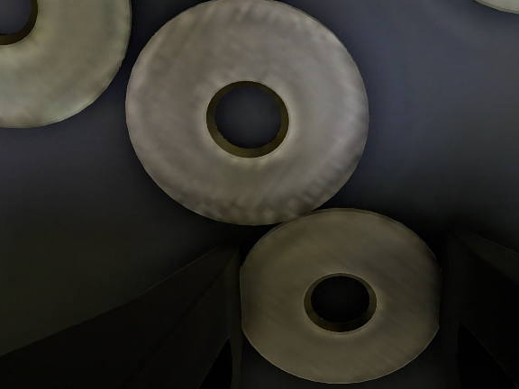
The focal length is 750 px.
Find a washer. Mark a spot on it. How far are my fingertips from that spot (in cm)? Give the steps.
Where the fingertips would meet: at (340, 276), depth: about 10.9 cm
Washer: at (387, 339), depth: about 11.1 cm
Ahead = object depth - fingertip depth = 11.1 - 10.9 = 0.2 cm
Right of the fingertips: about 0.7 cm
Down from the fingertips: about 0.9 cm
Total distance = sqrt(ahead^2 + right^2 + down^2) = sqrt(0.2^2 + 0.7^2 + 0.9^2) = 1.2 cm
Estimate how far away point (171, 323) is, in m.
0.066
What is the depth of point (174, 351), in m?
0.065
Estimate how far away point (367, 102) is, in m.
0.094
